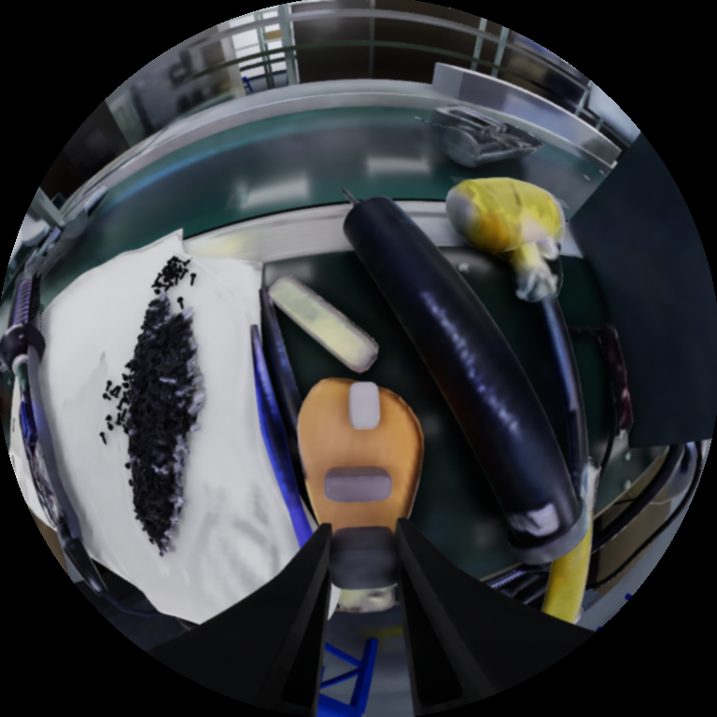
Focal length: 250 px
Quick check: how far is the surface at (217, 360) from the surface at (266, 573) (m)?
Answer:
0.116 m.
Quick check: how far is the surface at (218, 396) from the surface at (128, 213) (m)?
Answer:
0.435 m.
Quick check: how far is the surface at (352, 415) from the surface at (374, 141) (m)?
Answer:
0.376 m.
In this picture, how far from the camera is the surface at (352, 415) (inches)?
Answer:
3.9 in.
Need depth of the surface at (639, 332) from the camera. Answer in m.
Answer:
0.102 m.
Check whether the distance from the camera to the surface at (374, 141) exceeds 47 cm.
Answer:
Nope.
